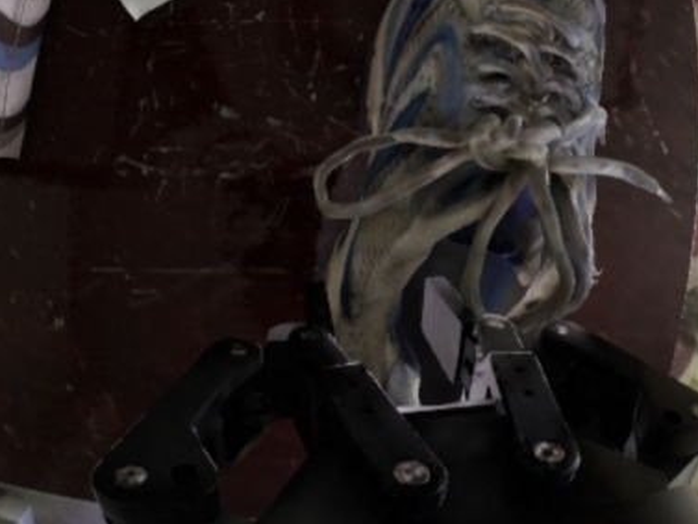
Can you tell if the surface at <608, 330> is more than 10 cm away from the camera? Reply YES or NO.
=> YES
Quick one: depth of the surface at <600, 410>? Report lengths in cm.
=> ~11.2 cm
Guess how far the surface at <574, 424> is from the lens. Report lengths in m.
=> ~0.121 m
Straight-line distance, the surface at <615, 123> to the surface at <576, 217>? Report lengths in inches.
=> ~6.1 in
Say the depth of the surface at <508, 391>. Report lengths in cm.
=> ~9.4 cm
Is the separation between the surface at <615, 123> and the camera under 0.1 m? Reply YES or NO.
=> NO
